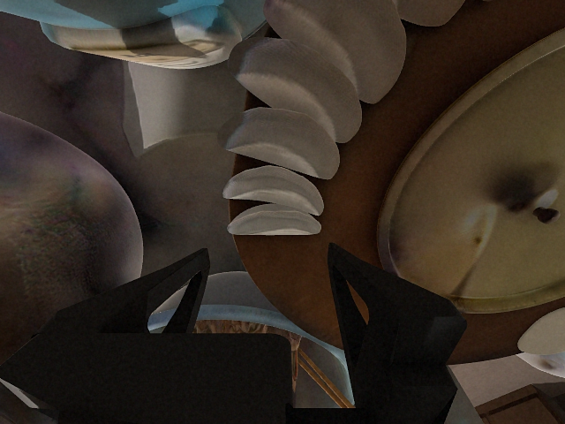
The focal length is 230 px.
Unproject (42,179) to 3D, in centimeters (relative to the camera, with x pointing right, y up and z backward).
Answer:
(-16.8, 2.3, -15.9)

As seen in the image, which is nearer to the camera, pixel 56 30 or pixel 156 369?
pixel 156 369

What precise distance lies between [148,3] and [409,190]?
0.166 metres

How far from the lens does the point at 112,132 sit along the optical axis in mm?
266

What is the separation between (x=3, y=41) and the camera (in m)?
0.225

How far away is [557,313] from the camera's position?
0.208 meters

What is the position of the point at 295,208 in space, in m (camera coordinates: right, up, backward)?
(0.009, 0.003, -0.152)

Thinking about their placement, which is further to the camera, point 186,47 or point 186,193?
point 186,193

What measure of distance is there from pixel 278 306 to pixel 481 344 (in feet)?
0.713

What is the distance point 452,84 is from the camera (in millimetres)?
125

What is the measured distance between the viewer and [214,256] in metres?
0.352

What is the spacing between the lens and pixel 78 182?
18.5 centimetres

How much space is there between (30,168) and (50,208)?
33mm

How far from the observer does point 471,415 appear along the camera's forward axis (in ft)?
1.261

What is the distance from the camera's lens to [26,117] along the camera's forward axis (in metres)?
0.258

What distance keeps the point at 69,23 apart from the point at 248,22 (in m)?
0.114

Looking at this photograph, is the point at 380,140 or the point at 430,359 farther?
the point at 380,140
